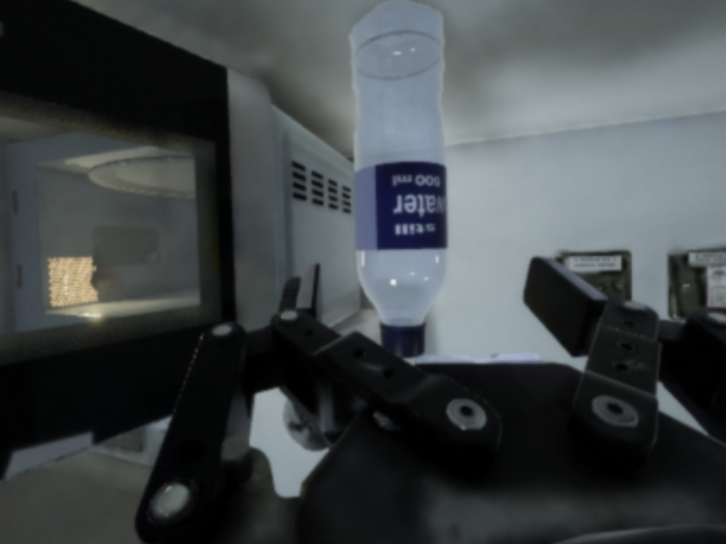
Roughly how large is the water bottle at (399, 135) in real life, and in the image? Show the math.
Physical span ≈ 19.8 cm
Edges: (395, 0), (405, 326)
Span in the image = √((405 - 395)² + (326 - 0)²) = 326 px
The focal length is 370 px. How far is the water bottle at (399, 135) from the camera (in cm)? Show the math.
Depth = focal length × physical span / span in the image = 370 × 19.8 / 326 = 22.5 cm
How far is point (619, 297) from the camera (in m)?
0.452
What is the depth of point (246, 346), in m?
0.105
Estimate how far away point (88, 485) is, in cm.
81.2
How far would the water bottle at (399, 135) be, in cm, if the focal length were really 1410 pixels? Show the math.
Depth = focal length × physical span / span in the image = 1410 × 19.8 / 326 = 85.6 cm
